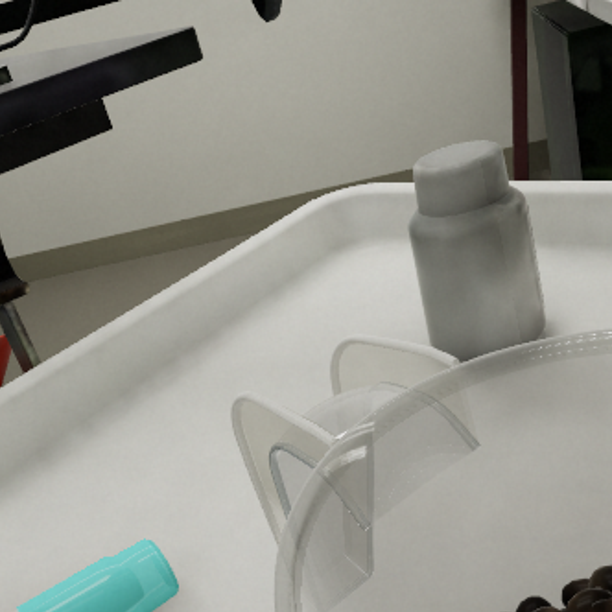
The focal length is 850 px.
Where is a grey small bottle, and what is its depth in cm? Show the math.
Pixel: (494, 257)
Endpoints: (415, 261), (532, 238)
Size in pixels = √((532 - 415)² + (261 - 238)²) = 119 px
Physical size ≈ 4.1 cm
Distance from the camera = focal length · physical size / size in pixels = 850 · 4.1 / 119 = 29.3 cm
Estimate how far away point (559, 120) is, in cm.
174.4
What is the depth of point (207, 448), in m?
0.296
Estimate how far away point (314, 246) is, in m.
0.421
